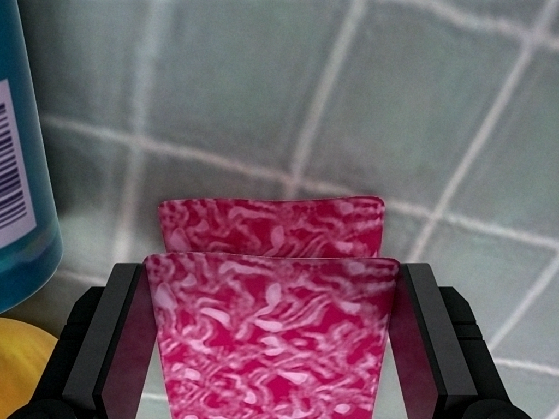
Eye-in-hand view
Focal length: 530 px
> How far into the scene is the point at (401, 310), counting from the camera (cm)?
about 11.5 cm
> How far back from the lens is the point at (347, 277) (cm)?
about 11.9 cm
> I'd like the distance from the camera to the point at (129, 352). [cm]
about 10.5 cm
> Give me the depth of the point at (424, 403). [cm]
about 9.7 cm
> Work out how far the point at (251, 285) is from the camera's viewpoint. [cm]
about 12.1 cm
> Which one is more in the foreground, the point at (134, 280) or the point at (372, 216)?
the point at (134, 280)
